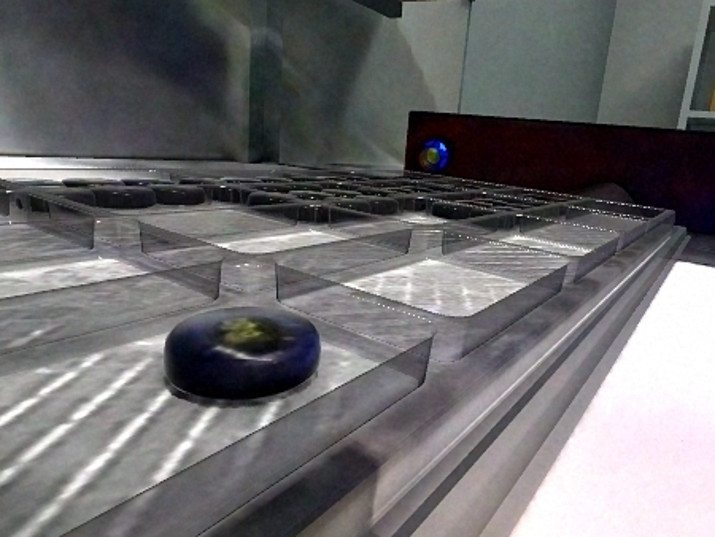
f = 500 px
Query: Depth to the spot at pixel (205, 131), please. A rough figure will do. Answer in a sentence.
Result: Relative to the camera, the spot at pixel (205, 131) sits at a depth of 83 cm.
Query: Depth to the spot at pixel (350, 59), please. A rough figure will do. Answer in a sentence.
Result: Relative to the camera, the spot at pixel (350, 59) sits at a depth of 106 cm.
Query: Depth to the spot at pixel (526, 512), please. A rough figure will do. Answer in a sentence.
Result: Relative to the camera, the spot at pixel (526, 512) sits at a depth of 9 cm.
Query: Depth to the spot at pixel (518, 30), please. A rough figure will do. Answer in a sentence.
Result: Relative to the camera, the spot at pixel (518, 30) sits at a depth of 170 cm.
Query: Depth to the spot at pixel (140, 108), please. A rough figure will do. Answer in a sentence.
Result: Relative to the camera, the spot at pixel (140, 108) sits at a depth of 74 cm.
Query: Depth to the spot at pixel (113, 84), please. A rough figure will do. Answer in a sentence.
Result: Relative to the camera, the spot at pixel (113, 84) sits at a depth of 71 cm.
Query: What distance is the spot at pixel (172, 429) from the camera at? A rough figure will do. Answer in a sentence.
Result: In camera coordinates, the spot at pixel (172, 429) has a depth of 9 cm.
